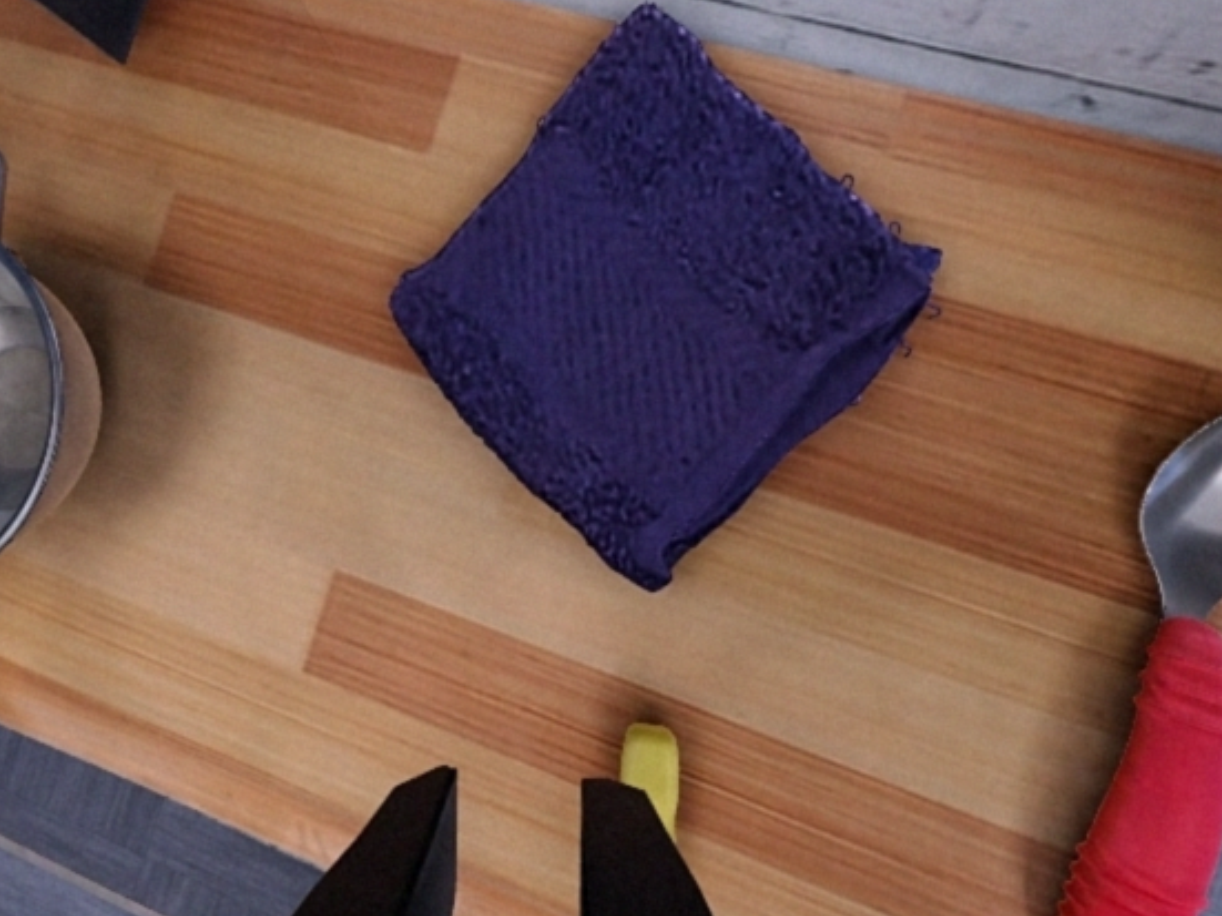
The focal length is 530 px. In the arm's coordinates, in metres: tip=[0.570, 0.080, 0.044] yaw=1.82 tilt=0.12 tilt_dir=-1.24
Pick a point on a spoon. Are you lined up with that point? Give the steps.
Spoon: at (1180, 775)
Going straight down, the gripper lands at: (557, 717)
Gap right in the image ≈ 0.135 m
Gap up in the image ≈ 0.005 m (measured parallel to the ground, though from here the point appears below the landing spot)
Image right, in the arm's axes = (cos(yaw), sin(yaw)) = (cos(1.82), sin(1.82)) = (-0.247, 0.969)
Image up, in the arm's axes = (-sin(yaw), cos(yaw)) = (-0.969, -0.247)
Move = gap right × image right + gap up × image up = 0.135 × (-0.247, 0.969) + 0.005 × (-0.969, -0.247) = (-0.038, 0.130) m
New position = tip + move = (0.570, 0.080) + (-0.038, 0.130) = (0.532, 0.210) m
Distance to move = √((-0.038)² + 0.130²) = 0.135 m
Lined up (within 0.02 m)? 0.135 ≥ 0.02, so no
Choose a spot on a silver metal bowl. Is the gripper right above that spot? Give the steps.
Silver metal bowl: at (16, 375)
Going straight down, the gripper lands at: (557, 717)
Gap right in the image ≈ -0.169 m
Gap up in the image ≈ 0.094 m
Image right, in the arm's axes = (cos(yaw), sin(yaw)) = (cos(1.82), sin(1.82)) = (-0.247, 0.969)
Image up, in the arm's axes = (-sin(yaw), cos(yaw)) = (-0.969, -0.247)
Move = gap right × image right + gap up × image up = -0.169 × (-0.247, 0.969) + 0.094 × (-0.969, -0.247) = (-0.049, -0.187) m
New position = tip + move = (0.570, 0.080) + (-0.049, -0.187) = (0.521, -0.107) m
Distance to move = √((-0.049)² + (-0.187)²) = 0.193 m
Lined up (within 0.02 m)? 0.193 ≥ 0.02, so no
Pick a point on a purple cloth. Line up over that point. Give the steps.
Purple cloth: at (688, 205)
Going straight down, the gripper lands at: (557, 717)
Gap right in the image ≈ 0.034 m
Gap up in the image ≈ 0.134 m
Image right, in the arm's axes = (cos(yaw), sin(yaw)) = (cos(1.82), sin(1.82)) = (-0.247, 0.969)
Image up, in the arm's axes = (-sin(yaw), cos(yaw)) = (-0.969, -0.247)
Move = gap right × image right + gap up × image up = 0.034 × (-0.247, 0.969) + 0.134 × (-0.969, -0.247) = (-0.138, 0.000) m
New position = tip + move = (0.570, 0.080) + (-0.138, 0.000) = (0.432, 0.080) m
Distance to move = √((-0.138)² + 0.000²) = 0.138 m
Lined up already (within 0.02 m)? 0.138 ≥ 0.02, so no
